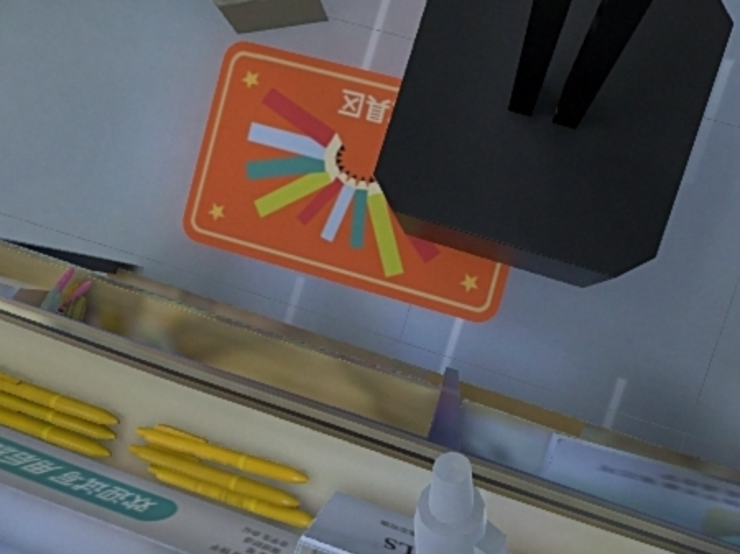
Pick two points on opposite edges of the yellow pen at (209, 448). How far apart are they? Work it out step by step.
True span ~ 14.3 cm
Edge pixels: (137, 427), (308, 479)
Span in pixels = sqrt((308 - 137)**2 + (479 - 427)**2) = 179 px
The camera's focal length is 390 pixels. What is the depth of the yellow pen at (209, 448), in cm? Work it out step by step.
Depth = focal length * true span / span in pixels = 390 * 14.3 / 179 = 31.2 cm
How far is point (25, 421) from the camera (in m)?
0.307
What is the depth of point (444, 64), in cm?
80.4
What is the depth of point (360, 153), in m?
1.069
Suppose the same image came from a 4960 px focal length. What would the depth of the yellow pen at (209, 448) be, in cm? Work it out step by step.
Depth = focal length * true span / span in pixels = 4960 * 14.3 / 179 = 396.2 cm
